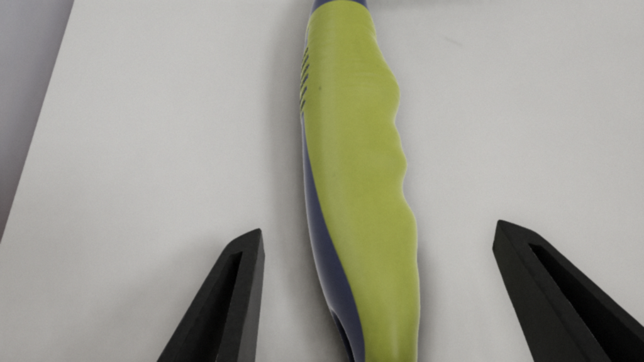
Is the surface at (229,158) leftwards compared to the claw? Yes or no? Answer: yes
Is the surface at (260,189) leftwards compared to the claw? Yes or no? Answer: yes
Is the surface at (109,158) leftwards compared to the claw? Yes or no? Answer: yes
how far forward along the tool axis is the surface at (229,158) relative to the finger tips
Tell me briefly. Answer: 4.7 centimeters from the fingertips.
How far away does the surface at (260,189) sit from the point where this was shot? Tell me briefly. Answer: Around 15.9 centimeters.
